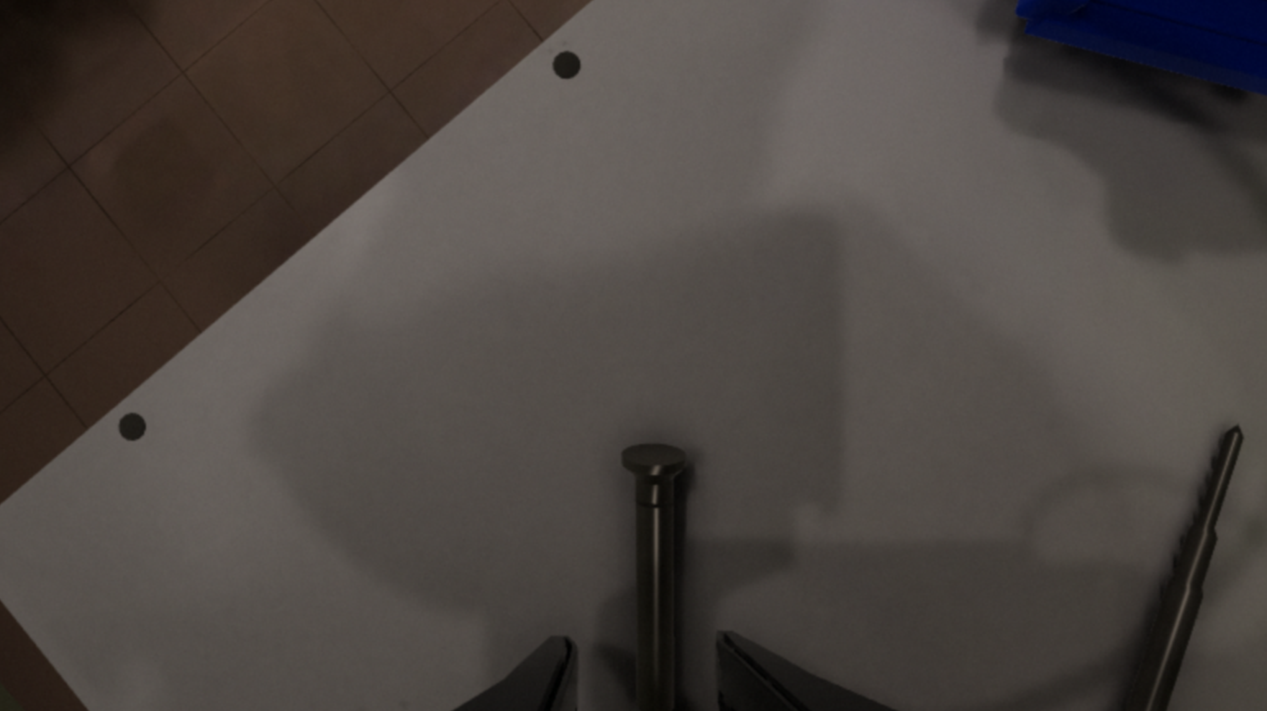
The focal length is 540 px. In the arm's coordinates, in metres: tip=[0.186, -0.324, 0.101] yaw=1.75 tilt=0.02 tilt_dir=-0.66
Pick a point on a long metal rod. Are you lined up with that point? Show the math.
Long metal rod: pixel (653, 703)
Spot straight below the gripper: (643, 643)
Gap right in the image ≈ 0.002 m
Gap up in the image ≈ -0.014 m
Image right, in the arm's axes = (cos(yaw), sin(yaw)) = (cos(1.75), sin(1.75)) = (-0.178, 0.984)
Image up, in the arm's axes = (-sin(yaw), cos(yaw)) = (-0.984, -0.178)
Move = gap right × image right + gap up × image up = 0.002 × (-0.178, 0.984) + (-0.014) × (-0.984, -0.178) = (0.013, 0.004) m
New position = tip + move = (0.186, -0.324) + (0.013, 0.004) = (0.199, -0.320) m
Length of the move = √(0.013² + 0.004²) = 0.014 m
Lined up (within 0.02 m)? 0.014 < 0.02, so yes
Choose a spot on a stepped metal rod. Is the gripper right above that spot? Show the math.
Stepped metal rod: pixel (1174, 611)
Spot straight below the gripper: (643, 643)
Gap right in the image ≈ 0.125 m
Gap up in the image ≈ 0.006 m
Image right, in the arm's axes = (cos(yaw), sin(yaw)) = (cos(1.75), sin(1.75)) = (-0.178, 0.984)
Image up, in the arm's axes = (-sin(yaw), cos(yaw)) = (-0.984, -0.178)
Move = gap right × image right + gap up × image up = 0.125 × (-0.178, 0.984) + 0.006 × (-0.984, -0.178) = (-0.028, 0.122) m
New position = tip + move = (0.186, -0.324) + (-0.028, 0.122) = (0.158, -0.202) m
Length of the move = √((-0.028)² + 0.122²) = 0.125 m
Lined up (within 0.02 m)? 0.125 ≥ 0.02, so no
